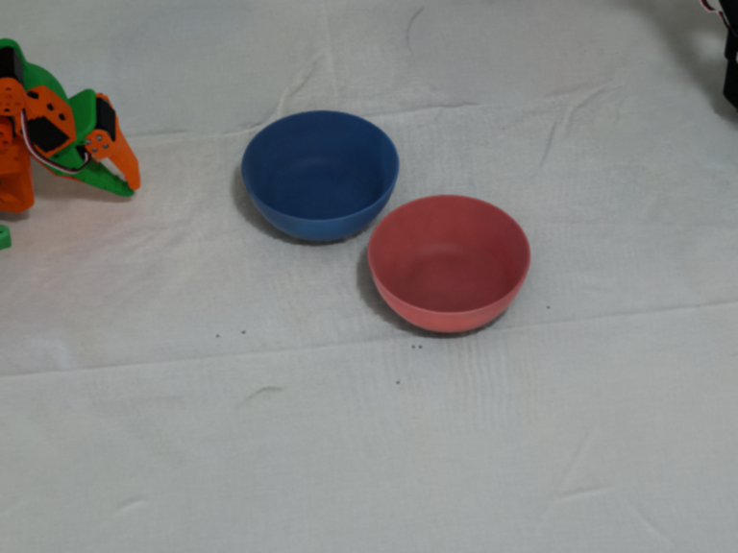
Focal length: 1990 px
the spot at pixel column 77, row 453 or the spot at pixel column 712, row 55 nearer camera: the spot at pixel column 77, row 453
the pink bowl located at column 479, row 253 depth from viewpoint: 1.6 m
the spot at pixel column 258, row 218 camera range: 1.6 m
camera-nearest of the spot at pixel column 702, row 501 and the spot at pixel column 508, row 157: the spot at pixel column 702, row 501
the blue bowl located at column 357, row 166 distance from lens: 1.7 m
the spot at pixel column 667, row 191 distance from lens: 1.6 m
